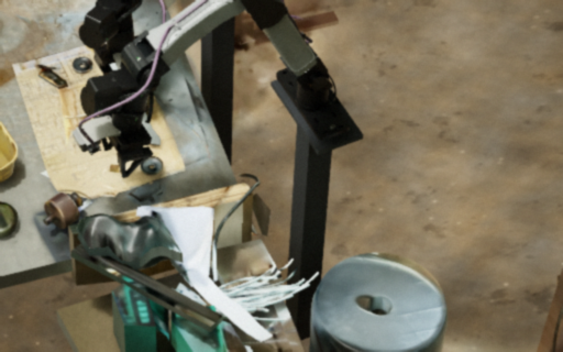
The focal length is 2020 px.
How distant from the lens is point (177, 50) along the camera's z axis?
3.71 metres

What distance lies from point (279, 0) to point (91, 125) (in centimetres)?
42.8

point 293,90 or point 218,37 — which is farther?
point 218,37

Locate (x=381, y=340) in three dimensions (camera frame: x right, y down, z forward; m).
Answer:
(0.206, 0.340, 4.175)

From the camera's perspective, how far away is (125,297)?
12.110 ft

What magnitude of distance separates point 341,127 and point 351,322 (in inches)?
17.06

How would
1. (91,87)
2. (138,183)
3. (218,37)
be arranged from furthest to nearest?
(218,37) → (138,183) → (91,87)

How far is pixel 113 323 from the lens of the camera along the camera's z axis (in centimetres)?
376.8

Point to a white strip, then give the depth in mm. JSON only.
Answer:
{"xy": [210, 290], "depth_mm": 3764}

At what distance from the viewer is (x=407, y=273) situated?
4.29m

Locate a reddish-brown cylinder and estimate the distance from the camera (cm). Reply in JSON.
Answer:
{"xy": [64, 210], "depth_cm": 385.6}

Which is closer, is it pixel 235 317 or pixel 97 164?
pixel 235 317

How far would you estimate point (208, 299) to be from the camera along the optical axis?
3.75 meters

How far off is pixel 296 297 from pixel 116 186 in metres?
0.73

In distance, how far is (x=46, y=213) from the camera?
390.2 cm

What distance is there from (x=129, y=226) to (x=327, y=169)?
619 millimetres

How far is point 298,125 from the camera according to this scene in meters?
4.09

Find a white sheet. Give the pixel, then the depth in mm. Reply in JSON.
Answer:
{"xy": [186, 229], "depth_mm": 3801}

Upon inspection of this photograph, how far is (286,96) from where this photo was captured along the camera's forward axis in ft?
13.55

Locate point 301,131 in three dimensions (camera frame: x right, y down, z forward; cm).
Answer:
(4.2, -9.2, 415.7)
